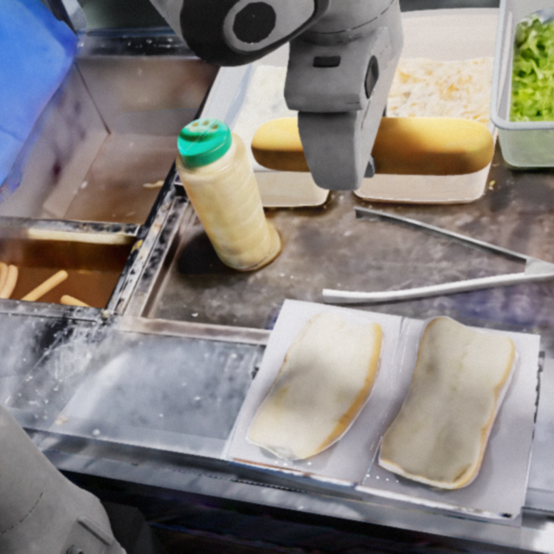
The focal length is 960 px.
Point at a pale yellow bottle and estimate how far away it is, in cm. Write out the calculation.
Position in the image: (235, 212)
Endpoints: (197, 215), (258, 192)
Size in pixels = √((258 - 197)² + (215 - 192)²) = 65 px
Actual size ≈ 8.1 cm
Depth = focal length · actual size / size in pixels = 960 · 8.1 / 65 = 119.6 cm
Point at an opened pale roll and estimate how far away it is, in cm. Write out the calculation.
Position in the image: (305, 386)
Endpoints: (286, 364), (360, 409)
Size in pixels = √((360 - 286)² + (409 - 364)²) = 87 px
Actual size ≈ 10.0 cm
Depth = focal length · actual size / size in pixels = 960 · 10.0 / 87 = 110.3 cm
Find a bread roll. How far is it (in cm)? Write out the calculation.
Position in the image: (428, 142)
Endpoints: (432, 117), (432, 175)
Size in pixels = 175 - 117 = 58 px
Actual size ≈ 5.1 cm
Depth = focal length · actual size / size in pixels = 960 · 5.1 / 58 = 84.4 cm
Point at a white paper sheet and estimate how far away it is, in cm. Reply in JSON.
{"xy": [339, 461], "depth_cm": 100.5}
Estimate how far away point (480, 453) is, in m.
0.976
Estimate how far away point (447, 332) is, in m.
1.052
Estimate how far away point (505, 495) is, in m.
0.930
